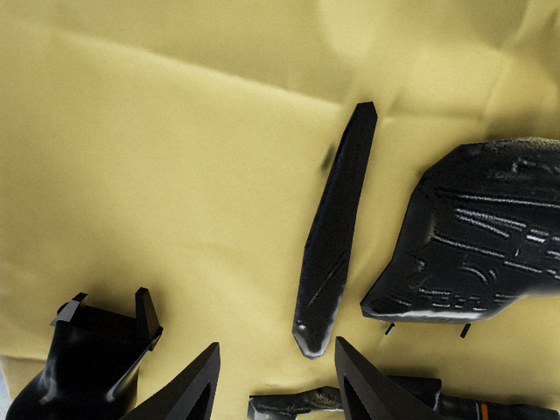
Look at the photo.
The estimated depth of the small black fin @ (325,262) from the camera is 0.134 m.
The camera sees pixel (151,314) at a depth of 0.138 m.
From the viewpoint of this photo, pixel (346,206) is 0.123 m away.
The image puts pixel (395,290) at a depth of 0.136 m.
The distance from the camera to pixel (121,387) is 0.128 m.
